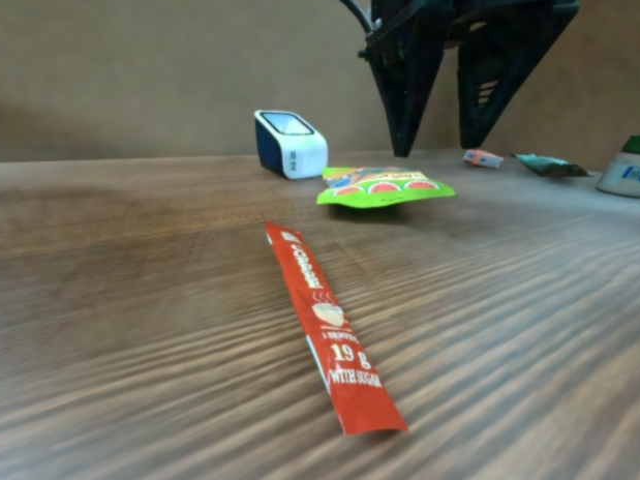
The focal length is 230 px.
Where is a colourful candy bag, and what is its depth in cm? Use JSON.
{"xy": [388, 184], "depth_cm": 25.3}
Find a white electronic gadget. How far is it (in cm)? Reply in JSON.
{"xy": [276, 130], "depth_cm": 36.0}
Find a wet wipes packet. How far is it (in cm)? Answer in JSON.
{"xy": [536, 167], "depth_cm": 48.1}
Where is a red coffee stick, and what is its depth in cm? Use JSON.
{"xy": [344, 365], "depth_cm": 9.0}
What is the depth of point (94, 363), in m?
0.104
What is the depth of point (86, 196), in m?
0.279
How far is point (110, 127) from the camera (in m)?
0.431
